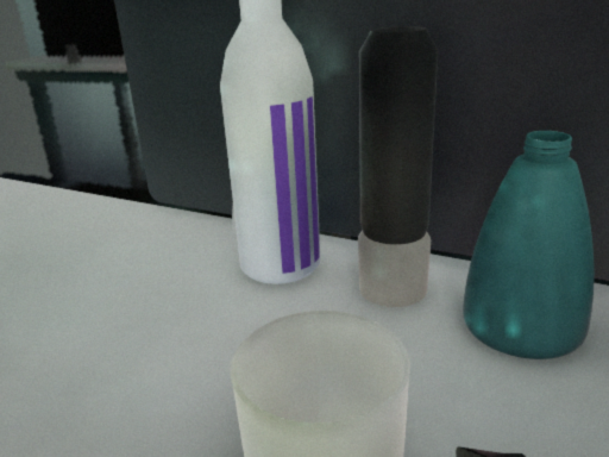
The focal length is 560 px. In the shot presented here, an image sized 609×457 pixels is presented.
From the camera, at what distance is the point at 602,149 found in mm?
381

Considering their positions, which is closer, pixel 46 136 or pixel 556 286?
pixel 556 286

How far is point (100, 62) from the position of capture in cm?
120.7

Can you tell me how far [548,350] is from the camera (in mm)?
354

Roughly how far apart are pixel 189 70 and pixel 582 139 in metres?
0.335

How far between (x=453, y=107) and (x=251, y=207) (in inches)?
6.74

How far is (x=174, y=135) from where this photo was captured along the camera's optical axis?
0.552 m

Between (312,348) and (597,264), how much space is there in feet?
0.815

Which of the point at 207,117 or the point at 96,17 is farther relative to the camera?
the point at 96,17

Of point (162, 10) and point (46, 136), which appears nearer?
point (162, 10)

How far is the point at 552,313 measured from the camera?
344 millimetres

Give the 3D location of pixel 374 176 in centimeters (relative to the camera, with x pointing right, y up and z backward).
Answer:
(4.9, 3.6, -38.8)

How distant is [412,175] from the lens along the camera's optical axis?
1.250 ft

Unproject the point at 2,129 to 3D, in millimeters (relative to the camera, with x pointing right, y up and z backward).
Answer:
(-770, 254, -1417)

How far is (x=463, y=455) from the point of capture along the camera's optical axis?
7.94 inches

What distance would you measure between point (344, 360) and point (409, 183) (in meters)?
0.144

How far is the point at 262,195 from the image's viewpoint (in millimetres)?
427
